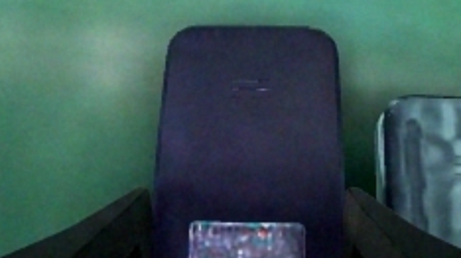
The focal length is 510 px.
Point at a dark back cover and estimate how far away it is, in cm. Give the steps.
Location: (274, 140)
Endpoints: (154, 221), (342, 221)
Size in pixels = 342 − 154 = 188 px
True size ≈ 4.6 cm
Distance = focal length × true size ÷ size in pixels = 510 × 4.6 ÷ 188 = 12.5 cm
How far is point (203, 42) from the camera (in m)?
0.13
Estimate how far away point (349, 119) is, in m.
0.14
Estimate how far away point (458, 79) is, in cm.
14.8
